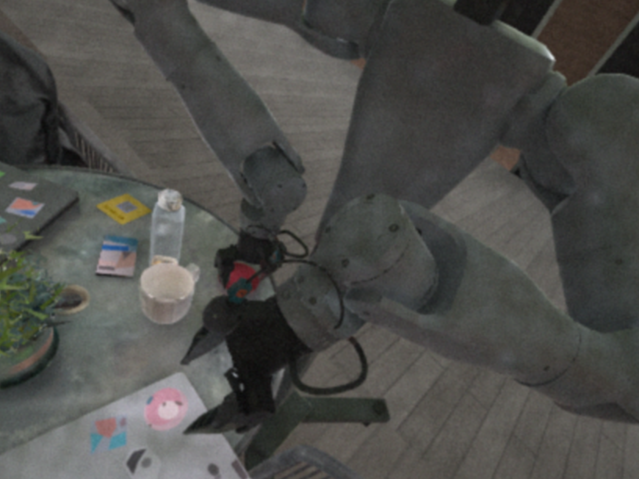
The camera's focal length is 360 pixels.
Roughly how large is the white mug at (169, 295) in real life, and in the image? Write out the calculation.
True size ≈ 10.8 cm
Opposite edges: (169, 263), (169, 323)
Size in the image = 323 − 263 = 60 px
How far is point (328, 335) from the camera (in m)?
0.313
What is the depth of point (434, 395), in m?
1.747
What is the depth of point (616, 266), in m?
0.385
